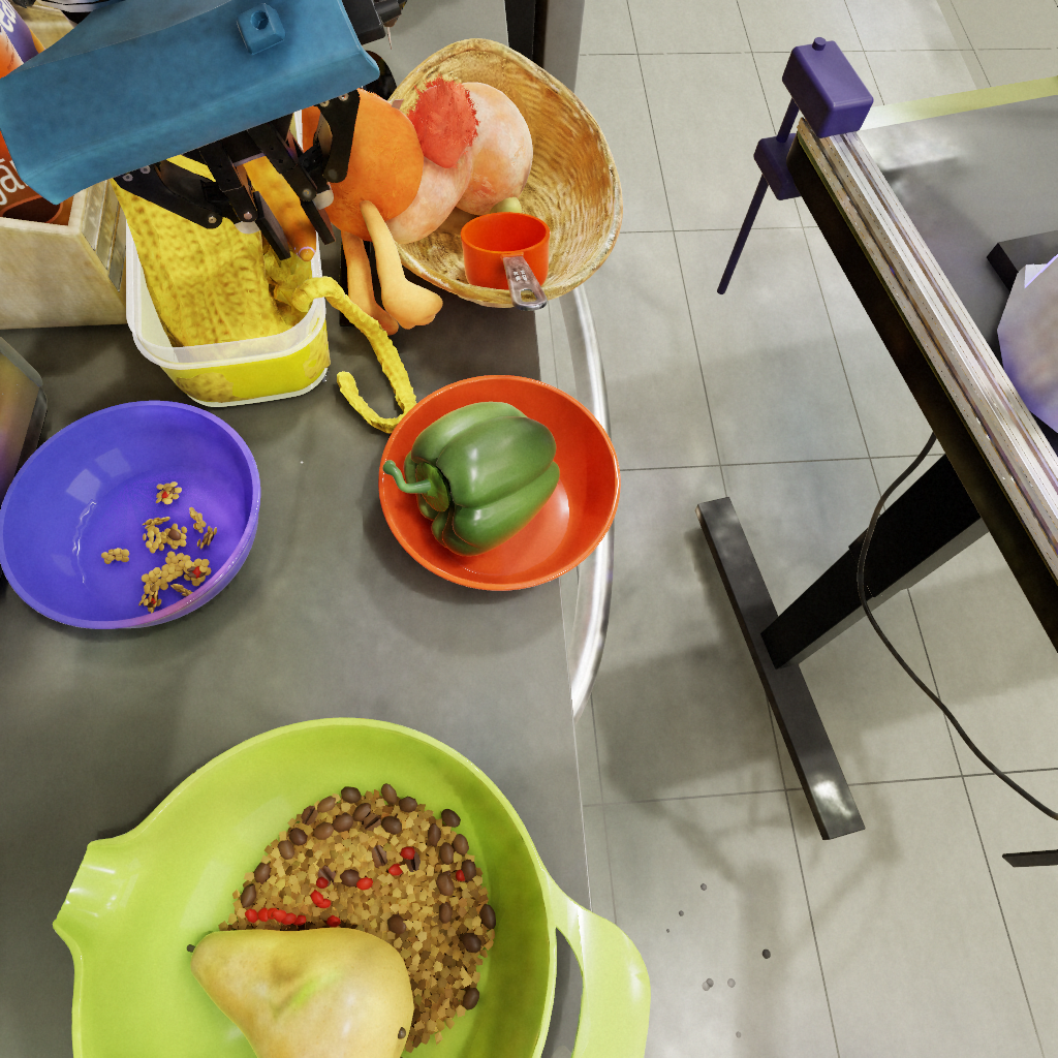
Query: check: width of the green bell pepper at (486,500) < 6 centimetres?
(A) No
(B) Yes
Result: A
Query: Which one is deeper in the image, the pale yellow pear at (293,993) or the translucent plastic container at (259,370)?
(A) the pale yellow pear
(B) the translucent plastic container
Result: B
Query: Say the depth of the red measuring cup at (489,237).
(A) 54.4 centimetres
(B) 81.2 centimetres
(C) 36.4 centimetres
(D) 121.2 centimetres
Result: A
